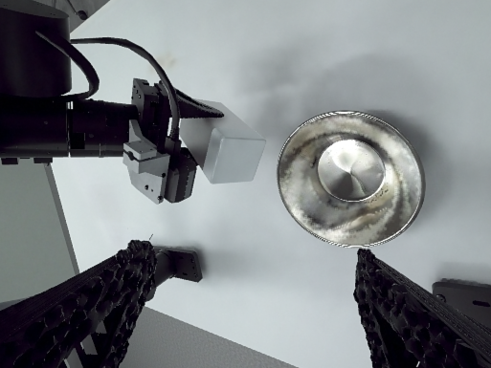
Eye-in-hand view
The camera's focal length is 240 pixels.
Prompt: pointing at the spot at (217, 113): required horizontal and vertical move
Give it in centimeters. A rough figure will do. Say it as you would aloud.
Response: five centimetres to the left, one centimetre up

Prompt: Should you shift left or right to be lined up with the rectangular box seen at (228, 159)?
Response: left

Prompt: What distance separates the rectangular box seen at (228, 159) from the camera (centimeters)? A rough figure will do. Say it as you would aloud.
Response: twenty-six centimetres

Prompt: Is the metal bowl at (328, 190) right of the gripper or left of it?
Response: right

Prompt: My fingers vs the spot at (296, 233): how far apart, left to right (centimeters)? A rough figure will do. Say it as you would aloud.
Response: six centimetres to the right

